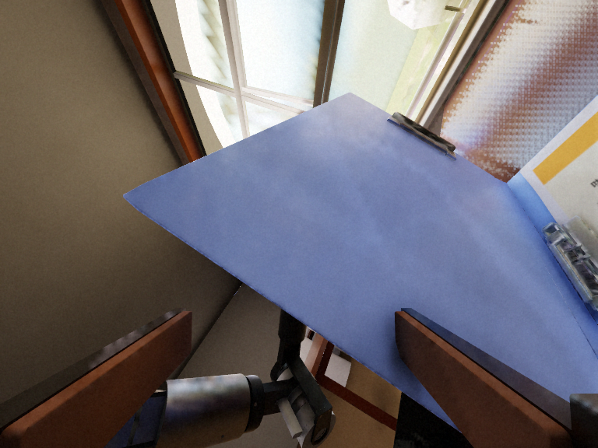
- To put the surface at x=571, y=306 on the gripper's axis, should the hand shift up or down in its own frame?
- down
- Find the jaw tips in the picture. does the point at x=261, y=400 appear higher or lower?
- lower
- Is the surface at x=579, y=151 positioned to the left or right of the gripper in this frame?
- right
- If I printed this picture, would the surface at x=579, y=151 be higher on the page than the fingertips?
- yes
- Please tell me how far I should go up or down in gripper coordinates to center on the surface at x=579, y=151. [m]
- up 0.116 meters
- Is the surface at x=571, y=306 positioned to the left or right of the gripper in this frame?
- right
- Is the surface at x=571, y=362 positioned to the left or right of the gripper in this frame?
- right
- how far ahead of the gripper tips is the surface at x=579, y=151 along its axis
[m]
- 0.115 meters
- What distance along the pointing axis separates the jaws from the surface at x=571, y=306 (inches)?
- 2.5 inches
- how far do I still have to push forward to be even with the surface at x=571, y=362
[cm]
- 3.0 centimeters
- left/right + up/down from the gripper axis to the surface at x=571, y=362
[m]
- right 0.140 meters / down 0.029 meters
